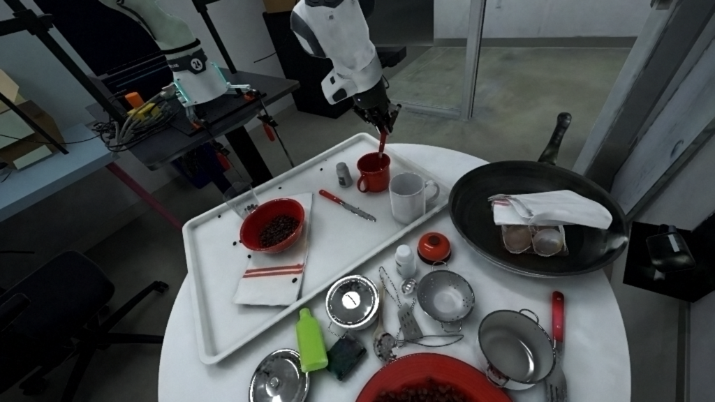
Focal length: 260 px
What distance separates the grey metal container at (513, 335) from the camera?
0.430 m

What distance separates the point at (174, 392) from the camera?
0.471 m

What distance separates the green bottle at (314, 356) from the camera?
0.431 m

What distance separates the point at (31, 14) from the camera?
0.682 m

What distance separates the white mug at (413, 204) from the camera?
0.580 m

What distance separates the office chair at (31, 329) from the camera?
0.983 m

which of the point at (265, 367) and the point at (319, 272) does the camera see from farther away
the point at (319, 272)

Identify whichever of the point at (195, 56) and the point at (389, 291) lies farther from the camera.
the point at (195, 56)

